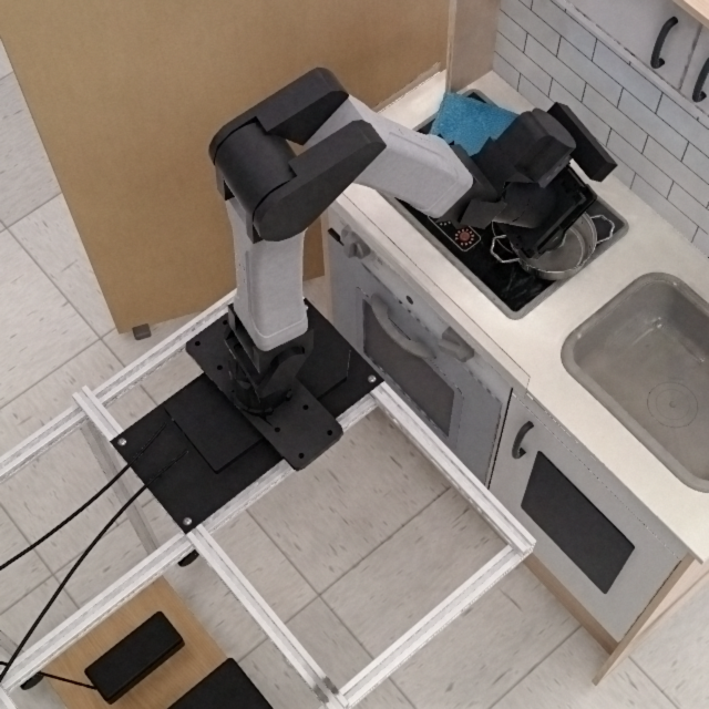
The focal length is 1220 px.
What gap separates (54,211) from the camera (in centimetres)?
228.4

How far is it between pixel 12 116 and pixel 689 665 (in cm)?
159.8

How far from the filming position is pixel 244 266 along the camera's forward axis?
110.0cm

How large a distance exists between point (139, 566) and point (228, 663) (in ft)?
1.023

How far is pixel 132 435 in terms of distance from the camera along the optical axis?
134.0 cm

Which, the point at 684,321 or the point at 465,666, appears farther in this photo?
the point at 465,666

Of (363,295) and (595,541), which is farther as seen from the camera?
(363,295)

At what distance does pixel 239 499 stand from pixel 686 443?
511 mm

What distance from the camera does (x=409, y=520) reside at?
200.0cm

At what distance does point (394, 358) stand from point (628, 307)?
1.243ft

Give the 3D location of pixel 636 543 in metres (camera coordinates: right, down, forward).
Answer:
(0.324, 0.217, 1.399)

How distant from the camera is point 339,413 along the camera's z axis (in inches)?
53.09

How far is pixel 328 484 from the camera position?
2030 mm

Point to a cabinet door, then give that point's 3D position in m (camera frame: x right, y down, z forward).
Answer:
(610,547), at (0.308, 0.232, 1.464)

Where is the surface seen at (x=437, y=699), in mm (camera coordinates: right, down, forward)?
(127, 529, 1869)

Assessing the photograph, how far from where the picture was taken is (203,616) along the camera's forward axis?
1.933 meters

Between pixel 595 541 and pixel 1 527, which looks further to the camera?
pixel 1 527

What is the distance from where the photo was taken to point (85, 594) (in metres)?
1.952
